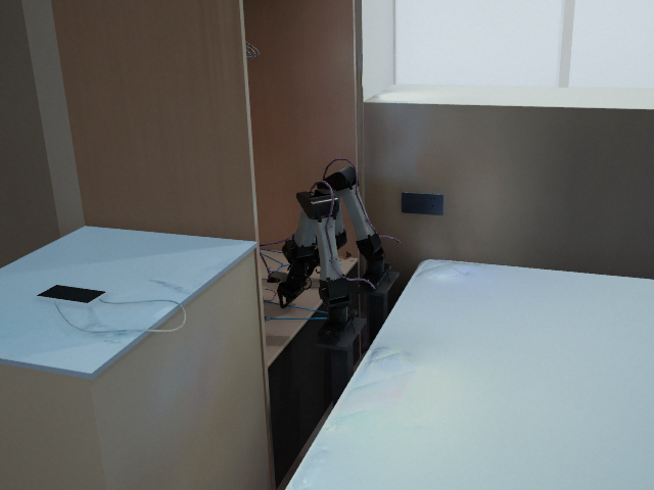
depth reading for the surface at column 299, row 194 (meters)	2.34
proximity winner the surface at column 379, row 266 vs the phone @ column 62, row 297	phone @ column 62, row 297
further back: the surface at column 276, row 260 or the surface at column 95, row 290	surface at column 276, row 260
